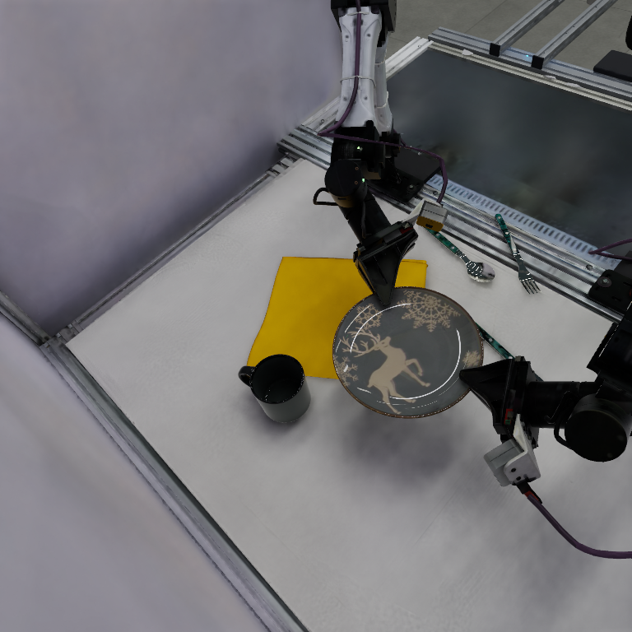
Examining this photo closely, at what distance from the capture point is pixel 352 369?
2.490 ft

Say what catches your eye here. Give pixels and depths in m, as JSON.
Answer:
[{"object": "grey plate", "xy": [411, 354], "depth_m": 0.761}, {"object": "spoon", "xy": [479, 269], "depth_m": 1.005}, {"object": "fork", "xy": [504, 229], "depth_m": 1.042}]

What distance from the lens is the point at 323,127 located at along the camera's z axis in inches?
52.97

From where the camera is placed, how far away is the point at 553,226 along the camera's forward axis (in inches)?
41.37

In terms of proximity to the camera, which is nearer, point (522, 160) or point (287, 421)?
point (287, 421)

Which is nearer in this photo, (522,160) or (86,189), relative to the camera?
(86,189)

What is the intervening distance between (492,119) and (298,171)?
49.6cm

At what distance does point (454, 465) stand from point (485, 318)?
0.935 ft

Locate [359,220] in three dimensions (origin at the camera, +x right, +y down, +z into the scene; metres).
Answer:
(0.068, -0.151, 0.810)

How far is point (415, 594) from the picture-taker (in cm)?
71.3

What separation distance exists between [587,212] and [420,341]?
0.553 metres

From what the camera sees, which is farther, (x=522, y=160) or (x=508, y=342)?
(x=522, y=160)

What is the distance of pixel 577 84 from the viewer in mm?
1293

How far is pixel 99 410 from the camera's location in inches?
38.63

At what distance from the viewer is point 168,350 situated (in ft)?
3.330

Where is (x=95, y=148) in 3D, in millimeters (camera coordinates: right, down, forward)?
(-429, -326, 1002)

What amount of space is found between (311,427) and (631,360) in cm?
49.6

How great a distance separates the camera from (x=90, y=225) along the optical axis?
42.51 inches
